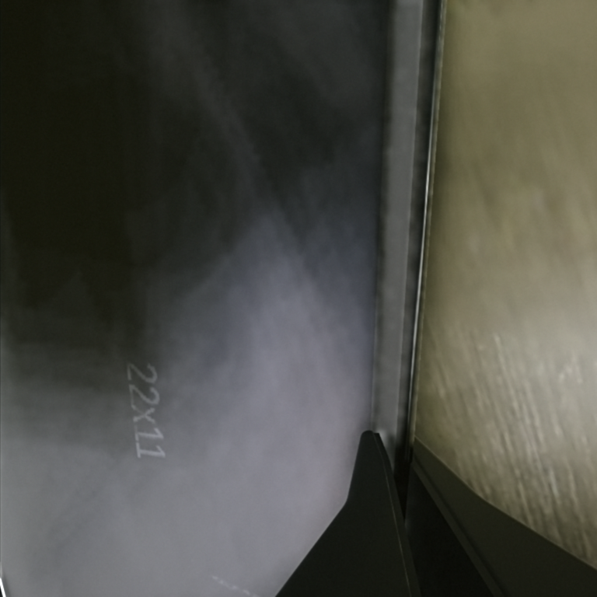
est. distance the surface at (151, 584) to the surface at (312, 539) - 0.046 metres
the surface at (331, 578) distance to camera - 0.062 metres
depth at the surface at (312, 539) - 0.128 metres
the surface at (184, 75)-the surface at (151, 584) closer to camera - the surface at (184, 75)
distance the surface at (72, 225) to the surface at (331, 578) - 0.082 metres
